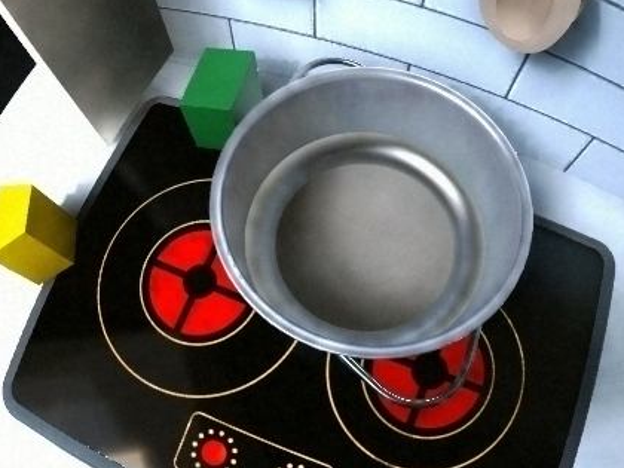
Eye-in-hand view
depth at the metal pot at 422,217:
219 mm
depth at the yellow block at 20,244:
185 mm
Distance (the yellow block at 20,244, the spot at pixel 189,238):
82 mm
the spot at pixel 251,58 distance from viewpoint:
217 mm
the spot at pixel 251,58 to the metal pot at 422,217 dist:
113 mm
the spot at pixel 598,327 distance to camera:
196 mm
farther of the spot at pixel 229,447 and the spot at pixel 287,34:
the spot at pixel 287,34
